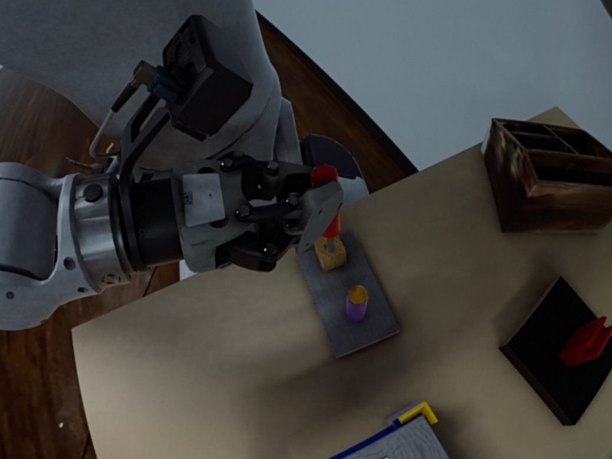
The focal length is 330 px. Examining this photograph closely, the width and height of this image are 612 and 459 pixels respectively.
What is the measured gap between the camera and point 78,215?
155 millimetres

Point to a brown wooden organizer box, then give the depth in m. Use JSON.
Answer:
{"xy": [579, 171], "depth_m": 0.351}

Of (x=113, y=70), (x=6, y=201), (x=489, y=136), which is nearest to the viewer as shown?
(x=6, y=201)

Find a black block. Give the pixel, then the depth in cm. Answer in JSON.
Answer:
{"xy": [575, 335], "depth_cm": 29.2}

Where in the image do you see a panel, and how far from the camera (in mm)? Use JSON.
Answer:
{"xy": [410, 452], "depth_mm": 242}

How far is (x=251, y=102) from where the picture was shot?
1.054 ft

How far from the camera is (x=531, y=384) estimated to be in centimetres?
30.5

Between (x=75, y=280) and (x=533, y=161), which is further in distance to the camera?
(x=533, y=161)

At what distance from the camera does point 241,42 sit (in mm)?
258

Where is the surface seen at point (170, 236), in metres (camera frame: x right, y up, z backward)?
(-0.081, -0.005, -0.185)

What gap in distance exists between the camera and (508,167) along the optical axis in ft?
1.277

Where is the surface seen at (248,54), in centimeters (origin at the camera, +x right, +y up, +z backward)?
(-5.5, 16.6, -27.9)

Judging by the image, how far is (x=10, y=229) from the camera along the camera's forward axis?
5.58 inches

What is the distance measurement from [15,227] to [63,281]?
0.048m

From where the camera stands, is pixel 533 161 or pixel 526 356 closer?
pixel 526 356

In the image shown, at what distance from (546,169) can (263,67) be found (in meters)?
0.388

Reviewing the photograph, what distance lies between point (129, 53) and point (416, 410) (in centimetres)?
38.3

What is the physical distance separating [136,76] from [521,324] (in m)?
0.443

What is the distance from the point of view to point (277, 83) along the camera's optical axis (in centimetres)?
37.7

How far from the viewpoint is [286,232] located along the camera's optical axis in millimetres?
215
